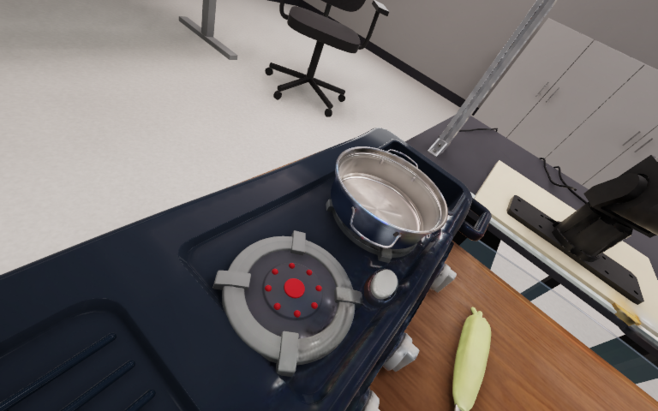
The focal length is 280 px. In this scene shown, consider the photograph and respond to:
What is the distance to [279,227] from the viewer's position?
0.209 m

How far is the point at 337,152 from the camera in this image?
303 mm

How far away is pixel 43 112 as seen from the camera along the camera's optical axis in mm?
1141

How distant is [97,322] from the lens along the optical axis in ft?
0.430

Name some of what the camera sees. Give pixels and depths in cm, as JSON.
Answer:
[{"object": "silver metal pot", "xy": [398, 218], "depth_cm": 24.9}, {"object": "spoon", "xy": [463, 373], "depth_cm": 20.8}]

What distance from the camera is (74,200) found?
932 millimetres

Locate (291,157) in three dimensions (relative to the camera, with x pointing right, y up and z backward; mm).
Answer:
(-201, 260, -1527)

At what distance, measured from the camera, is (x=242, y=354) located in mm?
139

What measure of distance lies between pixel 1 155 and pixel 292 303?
135.3cm

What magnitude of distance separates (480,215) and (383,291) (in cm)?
21.8

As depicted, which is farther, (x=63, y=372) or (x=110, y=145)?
(x=110, y=145)

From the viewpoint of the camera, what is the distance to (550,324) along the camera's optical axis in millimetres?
300

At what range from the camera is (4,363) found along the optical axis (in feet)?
0.366

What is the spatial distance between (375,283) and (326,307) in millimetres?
41

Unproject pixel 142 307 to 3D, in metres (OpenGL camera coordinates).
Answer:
(-0.091, -0.050, -0.138)

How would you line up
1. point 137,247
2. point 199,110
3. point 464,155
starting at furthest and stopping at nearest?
point 199,110, point 464,155, point 137,247

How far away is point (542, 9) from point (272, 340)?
1.664 feet

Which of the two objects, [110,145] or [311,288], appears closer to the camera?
[311,288]
